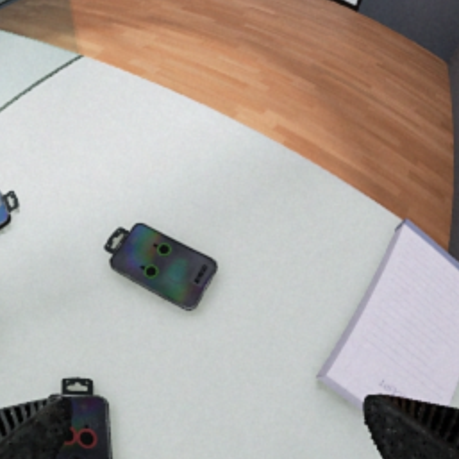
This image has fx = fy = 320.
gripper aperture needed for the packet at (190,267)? 2.2 inches
